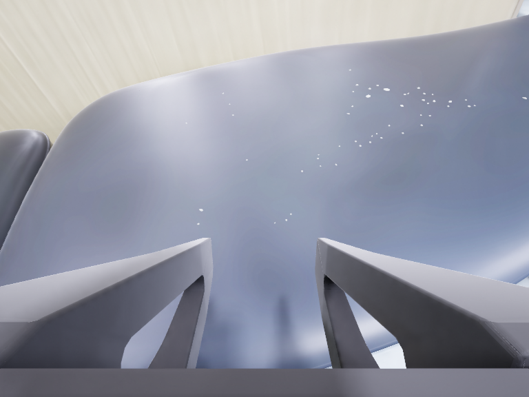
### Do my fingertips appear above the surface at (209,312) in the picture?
Yes.

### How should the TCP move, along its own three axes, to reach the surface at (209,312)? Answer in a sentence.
The gripper should go 32 mm to the left, 65 mm down and 46 mm forward.

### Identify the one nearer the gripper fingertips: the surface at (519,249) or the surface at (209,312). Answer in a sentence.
Go with the surface at (209,312).

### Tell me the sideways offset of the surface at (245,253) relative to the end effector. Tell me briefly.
Best guess: 12 mm to the left.

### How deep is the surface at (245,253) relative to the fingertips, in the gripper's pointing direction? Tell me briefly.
Roughly 76 mm ahead of the tips.

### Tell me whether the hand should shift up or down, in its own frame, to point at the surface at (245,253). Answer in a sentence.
In gripper coordinates, the vertical direction toward the surface at (245,253) is down.

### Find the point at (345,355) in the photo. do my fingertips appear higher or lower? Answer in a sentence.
In the photo, the fingertips appear higher than the point at (345,355).

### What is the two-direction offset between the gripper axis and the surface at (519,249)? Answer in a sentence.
To center the surface at (519,249) on the tool axis, the gripper moves 145 mm to the right and 30 mm down.

